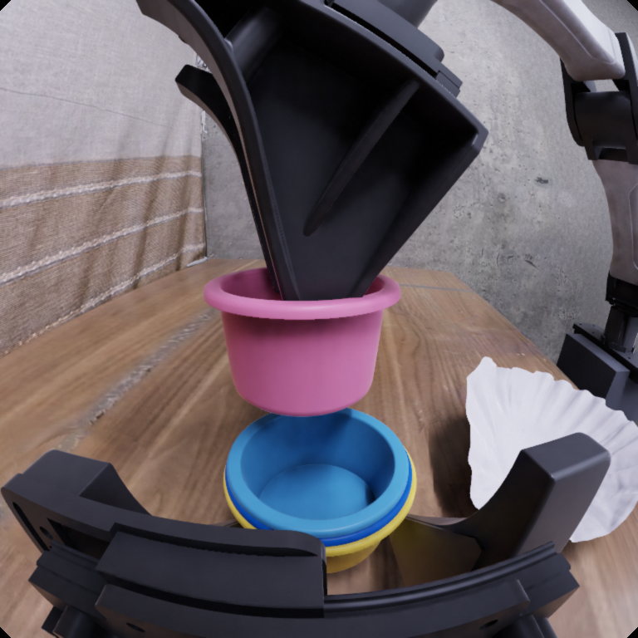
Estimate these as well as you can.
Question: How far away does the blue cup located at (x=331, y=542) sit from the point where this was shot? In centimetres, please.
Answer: Looks like 8.6 cm.

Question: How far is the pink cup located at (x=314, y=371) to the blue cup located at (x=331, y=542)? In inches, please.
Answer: That's roughly 2.4 in.

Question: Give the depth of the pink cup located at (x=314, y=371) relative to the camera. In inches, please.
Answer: Looks like 3.7 in.

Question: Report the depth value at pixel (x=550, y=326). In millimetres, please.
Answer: I'd say 837 mm.

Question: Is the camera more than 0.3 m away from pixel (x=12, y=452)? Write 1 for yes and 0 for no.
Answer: 0

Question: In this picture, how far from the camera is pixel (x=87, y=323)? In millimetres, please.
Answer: About 388 mm.

